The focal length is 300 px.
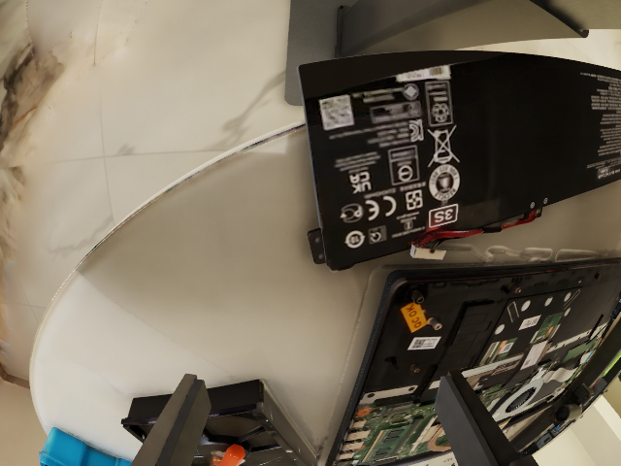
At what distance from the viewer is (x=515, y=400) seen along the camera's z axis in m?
0.226

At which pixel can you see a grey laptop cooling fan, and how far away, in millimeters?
(520, 396), 224 millimeters

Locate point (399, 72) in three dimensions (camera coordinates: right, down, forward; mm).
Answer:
(33, -60, 96)

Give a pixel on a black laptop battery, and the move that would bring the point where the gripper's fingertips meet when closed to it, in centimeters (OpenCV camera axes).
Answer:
(367, 133), offset (1.6, -9.2, 1.7)

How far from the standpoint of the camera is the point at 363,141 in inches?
4.16

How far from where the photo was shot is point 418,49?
530 millimetres

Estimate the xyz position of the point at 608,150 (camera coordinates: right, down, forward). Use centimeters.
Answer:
(20.8, -5.7, 12.6)

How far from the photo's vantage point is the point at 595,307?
0.198 meters

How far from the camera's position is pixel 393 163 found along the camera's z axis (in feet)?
0.364

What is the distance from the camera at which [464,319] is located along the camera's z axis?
0.154 m

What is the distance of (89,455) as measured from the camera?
0.184 metres

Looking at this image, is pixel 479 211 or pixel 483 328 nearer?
pixel 479 211

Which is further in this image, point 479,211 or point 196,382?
point 479,211

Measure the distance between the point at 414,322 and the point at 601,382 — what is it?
546 millimetres

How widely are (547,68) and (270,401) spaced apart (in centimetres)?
24.3

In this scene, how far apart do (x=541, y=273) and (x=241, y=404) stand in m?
0.200

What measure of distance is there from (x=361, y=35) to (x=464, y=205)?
0.661 meters

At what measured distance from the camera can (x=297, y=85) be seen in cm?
82.1

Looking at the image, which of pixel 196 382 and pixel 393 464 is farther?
pixel 393 464
